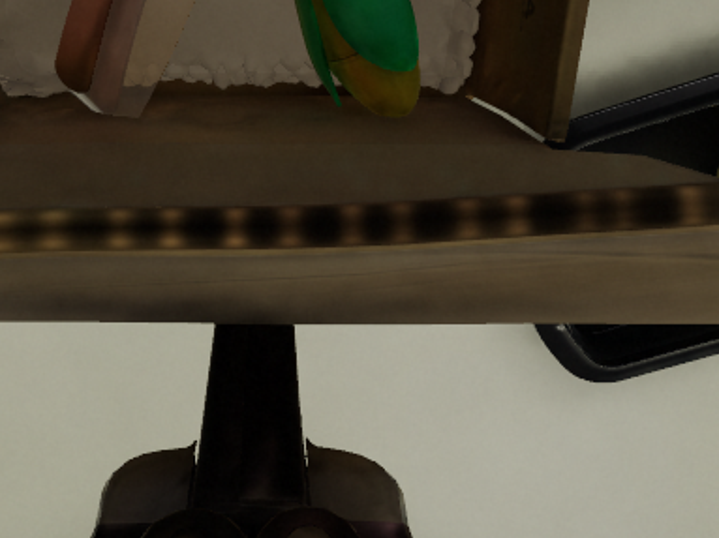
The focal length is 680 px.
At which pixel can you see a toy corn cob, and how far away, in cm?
(346,12), 26.5 cm

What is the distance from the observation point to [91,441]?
1.345 ft

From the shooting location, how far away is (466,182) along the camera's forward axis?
0.193 m

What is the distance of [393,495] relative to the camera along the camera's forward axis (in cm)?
8.2

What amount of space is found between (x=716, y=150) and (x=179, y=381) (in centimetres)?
32.1

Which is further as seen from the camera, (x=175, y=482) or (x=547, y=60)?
(x=547, y=60)

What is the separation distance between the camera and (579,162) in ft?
0.751

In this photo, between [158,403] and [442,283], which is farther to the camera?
[158,403]

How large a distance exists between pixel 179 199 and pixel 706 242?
13.2 centimetres

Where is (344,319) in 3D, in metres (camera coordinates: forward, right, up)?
(0.093, -0.002, -0.007)

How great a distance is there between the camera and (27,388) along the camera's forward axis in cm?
39.0

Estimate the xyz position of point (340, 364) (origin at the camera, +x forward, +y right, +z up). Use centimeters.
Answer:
(41.2, -1.2, -5.7)

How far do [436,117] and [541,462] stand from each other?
0.260 meters

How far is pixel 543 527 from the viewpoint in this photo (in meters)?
0.482

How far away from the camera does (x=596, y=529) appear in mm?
488

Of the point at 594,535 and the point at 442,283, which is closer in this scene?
the point at 442,283

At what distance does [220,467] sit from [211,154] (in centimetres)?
15.9

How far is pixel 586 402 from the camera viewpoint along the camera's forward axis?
0.445 metres
